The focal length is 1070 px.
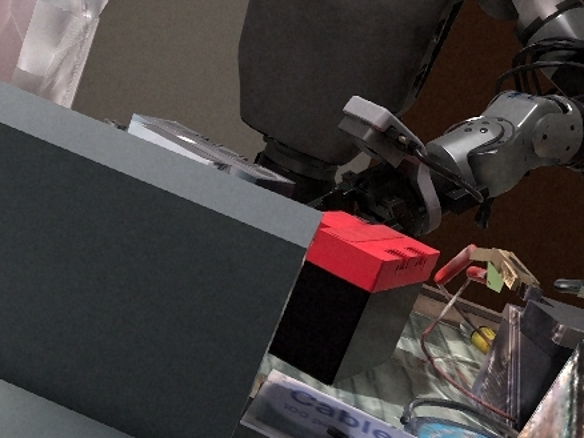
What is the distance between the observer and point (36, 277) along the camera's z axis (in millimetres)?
467

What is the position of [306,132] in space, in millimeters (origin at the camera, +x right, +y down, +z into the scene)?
(15, -91, 1118)

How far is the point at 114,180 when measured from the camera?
45.7 cm

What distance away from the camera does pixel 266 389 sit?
58.2cm

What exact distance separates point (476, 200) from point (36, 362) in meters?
0.432

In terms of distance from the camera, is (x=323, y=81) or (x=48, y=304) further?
(x=323, y=81)

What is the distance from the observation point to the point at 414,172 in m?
0.803

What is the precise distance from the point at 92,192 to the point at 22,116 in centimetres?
6.0

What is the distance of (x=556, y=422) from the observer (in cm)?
62.8

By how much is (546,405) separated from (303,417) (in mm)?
162

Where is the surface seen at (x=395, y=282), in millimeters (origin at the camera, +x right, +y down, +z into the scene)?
(64, 39, 662)

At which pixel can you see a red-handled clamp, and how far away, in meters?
[496, 270], 0.736 meters

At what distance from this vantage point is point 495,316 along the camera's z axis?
1.018 m

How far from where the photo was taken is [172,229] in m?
0.458

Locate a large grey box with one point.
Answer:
(36,189)

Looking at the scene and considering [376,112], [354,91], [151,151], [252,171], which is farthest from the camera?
[354,91]

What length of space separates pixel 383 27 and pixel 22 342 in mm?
652

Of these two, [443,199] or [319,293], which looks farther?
[443,199]

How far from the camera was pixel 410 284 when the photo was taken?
0.699 meters
